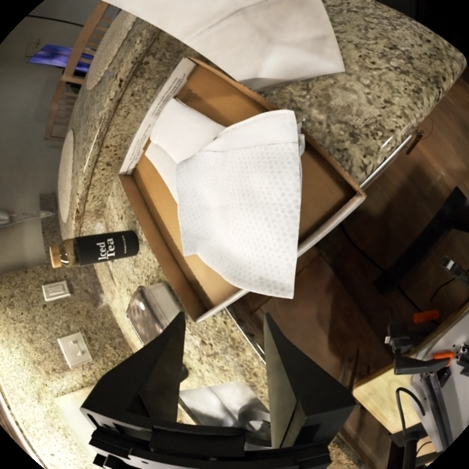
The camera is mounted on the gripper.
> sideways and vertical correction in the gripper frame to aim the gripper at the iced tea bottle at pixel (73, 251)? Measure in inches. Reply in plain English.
To line the gripper up with the iced tea bottle at pixel (73, 251) in its own frame, it should move 13.3 inches to the left and 0.6 inches down.
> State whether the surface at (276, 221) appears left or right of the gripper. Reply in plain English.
Looks like right.
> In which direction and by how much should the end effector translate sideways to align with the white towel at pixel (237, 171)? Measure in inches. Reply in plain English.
0.4 inches to the right.
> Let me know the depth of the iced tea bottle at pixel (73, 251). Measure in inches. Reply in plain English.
The iced tea bottle at pixel (73, 251) sits about 13.9 inches away.
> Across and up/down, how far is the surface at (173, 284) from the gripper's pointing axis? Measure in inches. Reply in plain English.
In the gripper frame, pointing the fingers straight at the surface at (173, 284) calls for a shift of 4.2 inches to the left and 2.9 inches down.
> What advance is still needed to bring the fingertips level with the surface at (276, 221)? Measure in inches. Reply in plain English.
Around 2.9 inches to go.
